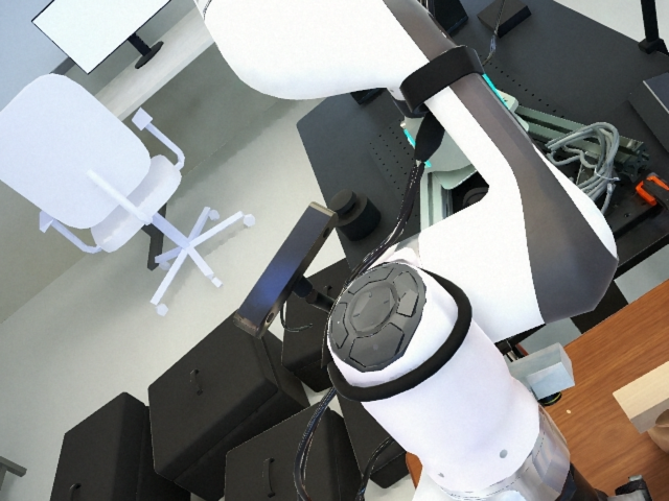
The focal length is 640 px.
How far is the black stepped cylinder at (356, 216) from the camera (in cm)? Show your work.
Physical size ≈ 9.5 cm
Opposite edges: (335, 195), (372, 232)
Size in the image = √((372 - 335)² + (232 - 195)²) = 52 px
Depth = focal length × physical size / size in the image = 640 × 9.5 / 52 = 116.9 cm
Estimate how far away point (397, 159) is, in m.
1.24
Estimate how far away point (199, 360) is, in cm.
210.4
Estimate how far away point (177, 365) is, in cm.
216.8
